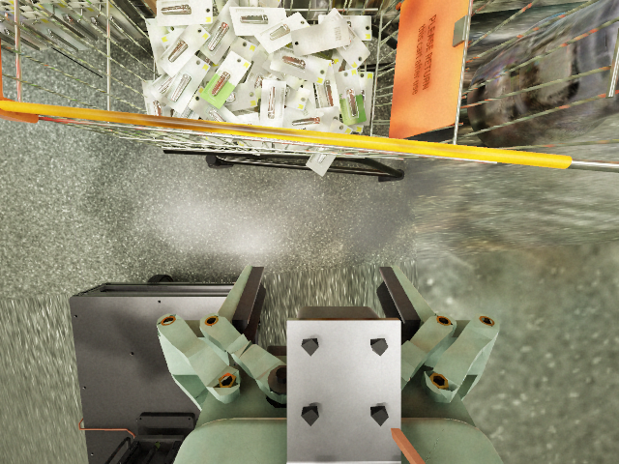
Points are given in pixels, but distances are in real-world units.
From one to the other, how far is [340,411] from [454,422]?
3.8 centimetres

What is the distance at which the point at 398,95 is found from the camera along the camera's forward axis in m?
0.50

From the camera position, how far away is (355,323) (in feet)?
0.20

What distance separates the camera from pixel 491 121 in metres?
0.92

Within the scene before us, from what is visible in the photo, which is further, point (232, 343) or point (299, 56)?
point (299, 56)

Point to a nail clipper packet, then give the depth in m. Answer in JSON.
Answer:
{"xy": [44, 29], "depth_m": 0.620}

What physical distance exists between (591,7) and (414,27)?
1.870 ft

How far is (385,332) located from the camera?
6.0 centimetres

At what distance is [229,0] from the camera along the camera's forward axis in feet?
1.74

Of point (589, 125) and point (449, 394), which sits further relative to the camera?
point (589, 125)

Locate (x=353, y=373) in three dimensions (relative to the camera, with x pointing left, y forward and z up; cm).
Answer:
(-1.0, 6.0, -3.4)

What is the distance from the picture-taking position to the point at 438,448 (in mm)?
66

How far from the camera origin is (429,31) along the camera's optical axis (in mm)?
430

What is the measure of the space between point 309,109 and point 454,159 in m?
0.38

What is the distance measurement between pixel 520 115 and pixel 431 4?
0.64 meters

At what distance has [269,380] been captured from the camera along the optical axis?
3.41 inches

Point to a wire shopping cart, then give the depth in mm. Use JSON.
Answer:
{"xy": [439, 63], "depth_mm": 412}

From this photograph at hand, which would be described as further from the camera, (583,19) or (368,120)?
(583,19)

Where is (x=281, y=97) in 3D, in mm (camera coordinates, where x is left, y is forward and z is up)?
(59, 546, 291)
